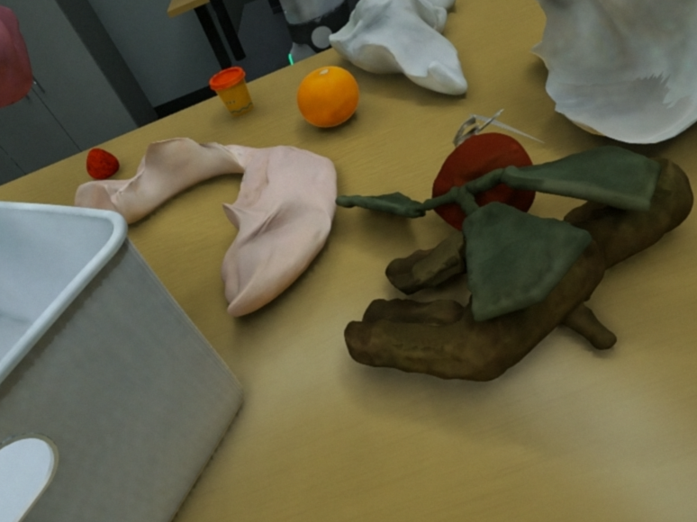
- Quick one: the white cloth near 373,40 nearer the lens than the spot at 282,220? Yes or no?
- No
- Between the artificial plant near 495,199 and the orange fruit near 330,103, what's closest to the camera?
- The artificial plant
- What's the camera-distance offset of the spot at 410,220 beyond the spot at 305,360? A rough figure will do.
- Roughly 7 cm
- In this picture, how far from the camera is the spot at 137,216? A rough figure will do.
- Roughly 50 cm
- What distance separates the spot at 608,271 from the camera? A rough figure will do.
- Roughly 31 cm
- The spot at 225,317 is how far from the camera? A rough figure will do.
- Roughly 37 cm
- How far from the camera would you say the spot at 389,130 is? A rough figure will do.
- Roughly 50 cm
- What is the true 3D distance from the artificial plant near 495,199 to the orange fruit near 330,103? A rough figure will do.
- Roughly 26 cm
